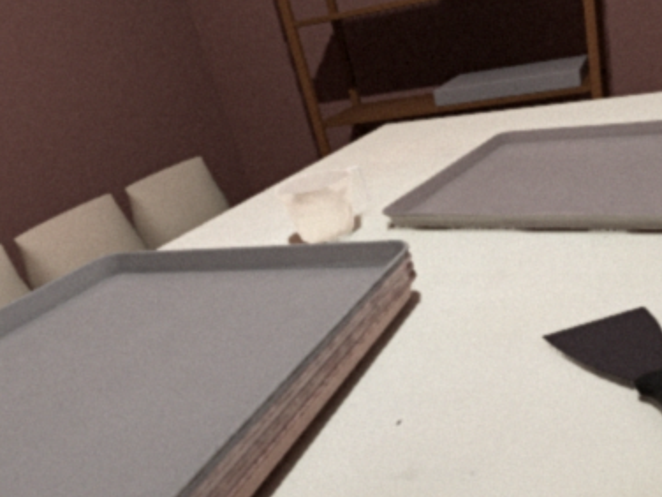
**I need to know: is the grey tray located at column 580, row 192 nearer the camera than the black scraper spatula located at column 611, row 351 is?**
No

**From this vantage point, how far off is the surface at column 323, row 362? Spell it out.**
Forty-nine centimetres

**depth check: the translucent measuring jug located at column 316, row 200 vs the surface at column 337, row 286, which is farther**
The translucent measuring jug located at column 316, row 200

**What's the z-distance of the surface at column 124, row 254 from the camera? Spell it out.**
Eighty-seven centimetres

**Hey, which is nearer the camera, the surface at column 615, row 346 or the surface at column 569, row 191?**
The surface at column 615, row 346

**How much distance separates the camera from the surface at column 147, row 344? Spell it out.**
Sixty-three centimetres

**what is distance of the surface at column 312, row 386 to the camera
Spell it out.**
Forty-eight centimetres

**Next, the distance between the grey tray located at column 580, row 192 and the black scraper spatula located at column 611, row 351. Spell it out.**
Forty-two centimetres

